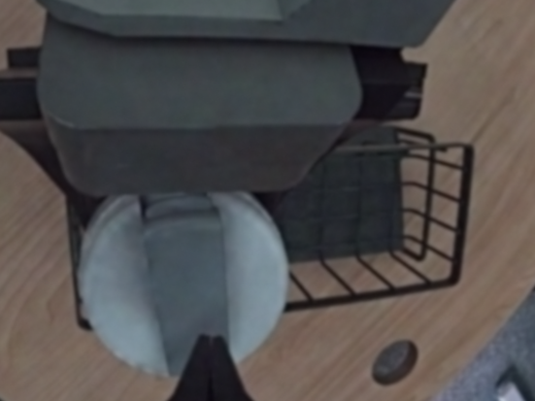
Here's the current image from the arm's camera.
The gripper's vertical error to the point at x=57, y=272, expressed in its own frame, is 46 millimeters down.
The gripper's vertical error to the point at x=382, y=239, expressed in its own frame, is 20 millimeters down.
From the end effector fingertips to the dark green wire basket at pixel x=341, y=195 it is 230 millimeters.
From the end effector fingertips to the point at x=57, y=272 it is 240 millimeters.
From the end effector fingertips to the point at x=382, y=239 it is 233 millimeters.
